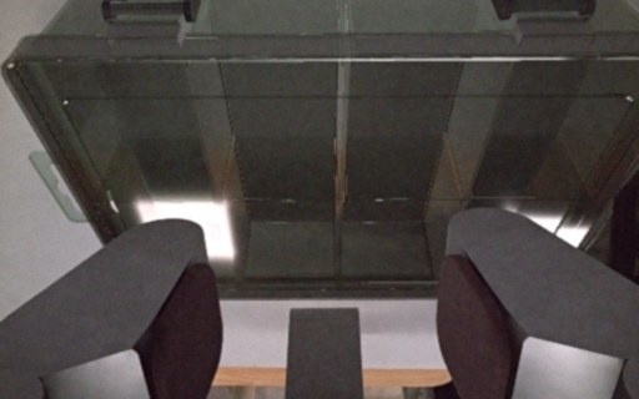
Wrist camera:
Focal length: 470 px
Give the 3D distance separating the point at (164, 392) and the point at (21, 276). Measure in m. The distance is about 0.267 metres.
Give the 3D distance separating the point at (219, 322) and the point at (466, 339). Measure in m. The distance is about 0.057 metres.
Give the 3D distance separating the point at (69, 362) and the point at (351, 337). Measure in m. The distance is about 0.153 metres.
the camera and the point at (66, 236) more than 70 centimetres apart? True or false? false
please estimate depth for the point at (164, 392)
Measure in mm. Its depth is about 86 millimetres.
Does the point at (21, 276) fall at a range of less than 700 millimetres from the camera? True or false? true
